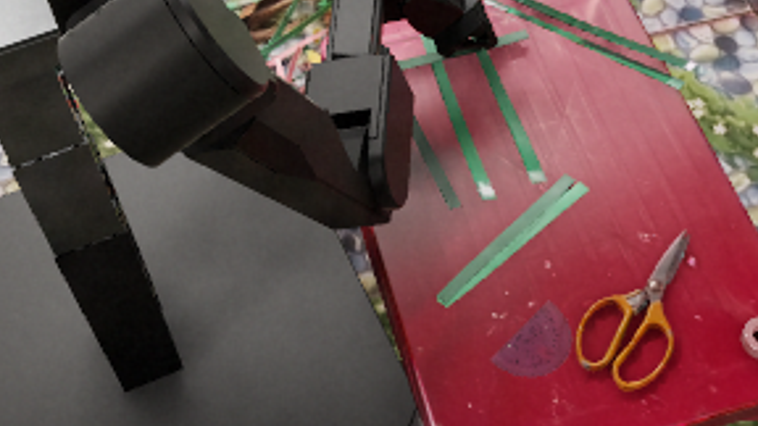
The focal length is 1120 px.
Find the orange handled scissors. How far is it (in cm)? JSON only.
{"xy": [656, 319], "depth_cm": 121.0}
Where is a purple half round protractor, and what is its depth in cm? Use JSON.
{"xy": [548, 327], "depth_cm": 122.0}
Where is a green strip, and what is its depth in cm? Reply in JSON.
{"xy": [519, 222], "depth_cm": 130.1}
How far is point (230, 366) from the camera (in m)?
1.468
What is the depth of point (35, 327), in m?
1.516
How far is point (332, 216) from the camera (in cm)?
111.9
